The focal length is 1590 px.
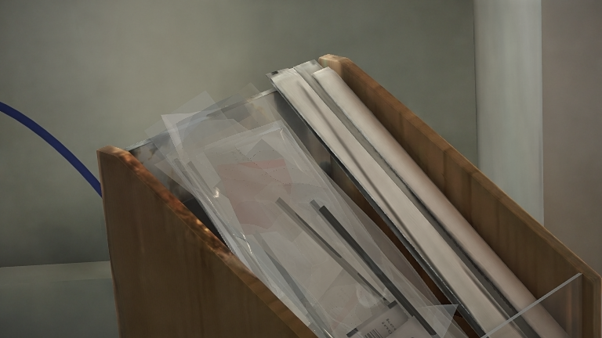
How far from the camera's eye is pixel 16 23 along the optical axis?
129.5 centimetres

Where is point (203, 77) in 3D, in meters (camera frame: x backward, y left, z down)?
(-1.312, 0.080, -0.076)

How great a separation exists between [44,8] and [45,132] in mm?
138

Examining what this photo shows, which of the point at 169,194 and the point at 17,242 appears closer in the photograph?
the point at 169,194

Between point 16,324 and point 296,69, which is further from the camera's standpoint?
point 16,324

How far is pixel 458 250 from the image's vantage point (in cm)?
82.7

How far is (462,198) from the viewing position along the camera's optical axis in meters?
0.83

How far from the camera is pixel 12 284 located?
52.92 inches

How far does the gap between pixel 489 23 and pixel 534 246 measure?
0.37 meters

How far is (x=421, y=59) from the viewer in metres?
1.30

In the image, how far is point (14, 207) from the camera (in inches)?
53.41

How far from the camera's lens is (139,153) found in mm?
786

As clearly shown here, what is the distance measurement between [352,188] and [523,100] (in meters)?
0.14

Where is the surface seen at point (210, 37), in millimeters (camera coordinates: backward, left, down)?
(-1299, 74, -108)

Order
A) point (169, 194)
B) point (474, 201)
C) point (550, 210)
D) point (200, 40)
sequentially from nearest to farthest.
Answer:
point (169, 194) → point (474, 201) → point (550, 210) → point (200, 40)

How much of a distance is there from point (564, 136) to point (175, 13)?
0.50m

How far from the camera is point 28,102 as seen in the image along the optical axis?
132.1 centimetres

